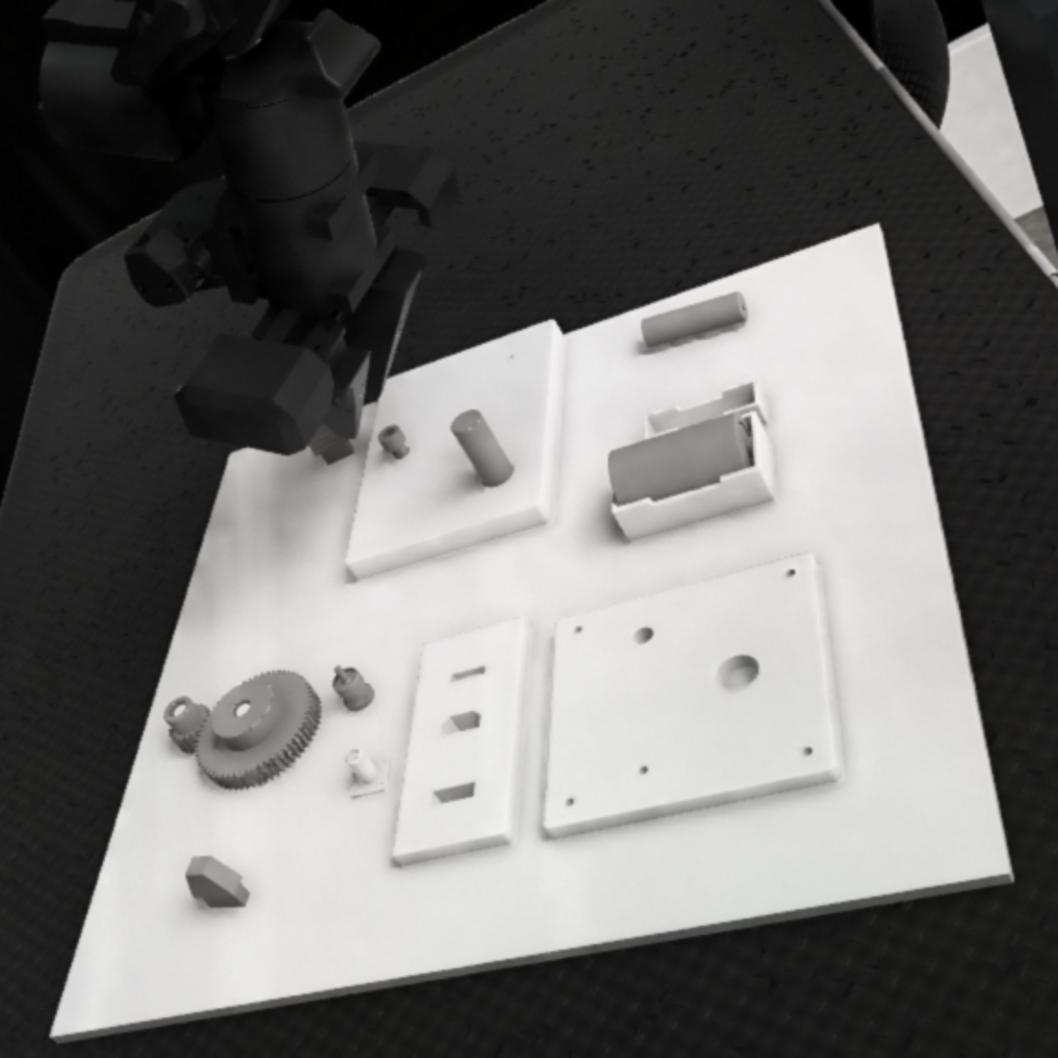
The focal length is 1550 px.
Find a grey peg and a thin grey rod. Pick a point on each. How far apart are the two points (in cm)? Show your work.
Grey peg: pixel (472, 441), depth ~ 72.6 cm
Thin grey rod: pixel (711, 316), depth ~ 75.6 cm
Gap in the image plane ~ 13.5 cm
Depth gap = 75.6 - 72.6 = 3.0 cm
Total distance = sqrt(gap in the image plane**2 + depth gap**2) = sqrt(13.5**2 + 3.0**2) = 13.8 cm
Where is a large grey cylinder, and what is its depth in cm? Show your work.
Pixel: (656, 456)
Edges: (611, 483), (752, 439)
Apparent size = sqrt((752 - 611)**2 + (483 - 439)**2) = 148 px
Actual size ~ 6.2 cm
Depth = focal length * actual size / apparent size = 1550 * 6.2 / 148 = 64.9 cm
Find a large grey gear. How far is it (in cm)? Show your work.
Pixel: (237, 757)
Edges: (210, 778), (307, 681)
Apparent size = sqrt((307 - 210)**2 + (778 - 681)**2) = 137 px
Actual size ~ 6.2 cm
Depth = focal length * actual size / apparent size = 1550 * 6.2 / 137 = 70.1 cm
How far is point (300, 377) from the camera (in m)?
0.662
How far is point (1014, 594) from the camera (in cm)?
56.5
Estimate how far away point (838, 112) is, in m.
0.865
